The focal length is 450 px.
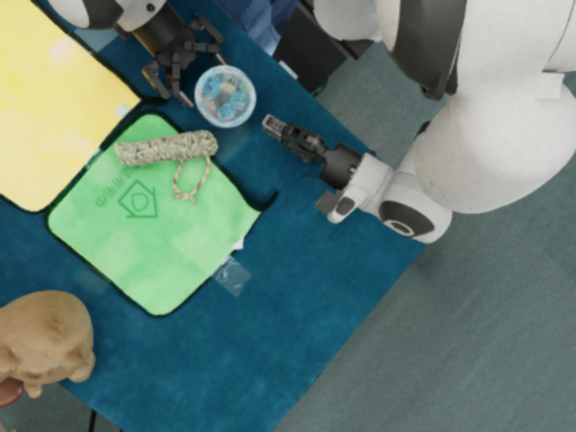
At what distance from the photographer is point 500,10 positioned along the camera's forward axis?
282 mm

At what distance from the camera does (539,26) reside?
0.286 m

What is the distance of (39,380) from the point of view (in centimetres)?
70.6

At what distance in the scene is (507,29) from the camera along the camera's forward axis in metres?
0.289

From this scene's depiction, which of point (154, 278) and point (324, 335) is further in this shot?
point (324, 335)

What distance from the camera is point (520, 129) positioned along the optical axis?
0.328 m

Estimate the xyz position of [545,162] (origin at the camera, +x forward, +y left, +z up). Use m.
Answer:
(0.333, -0.188, 0.039)

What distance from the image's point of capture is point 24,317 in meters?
0.683

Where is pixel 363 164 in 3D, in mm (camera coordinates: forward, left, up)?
(742, -124, 83)

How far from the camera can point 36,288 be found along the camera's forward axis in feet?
2.625

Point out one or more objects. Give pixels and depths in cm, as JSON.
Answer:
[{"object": "brown rounded toy", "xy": [34, 332], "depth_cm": 67.9}, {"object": "rope", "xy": [189, 149], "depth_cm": 79.5}, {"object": "green towel", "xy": [117, 217], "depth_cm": 81.9}]

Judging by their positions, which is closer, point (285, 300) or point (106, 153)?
point (106, 153)

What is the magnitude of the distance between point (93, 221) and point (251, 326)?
34.9 centimetres

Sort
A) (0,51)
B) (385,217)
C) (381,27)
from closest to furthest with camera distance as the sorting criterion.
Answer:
(381,27), (385,217), (0,51)

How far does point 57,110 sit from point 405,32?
2.262ft

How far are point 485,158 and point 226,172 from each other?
574 mm

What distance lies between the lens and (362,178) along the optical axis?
73.8cm

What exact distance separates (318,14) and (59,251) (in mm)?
641
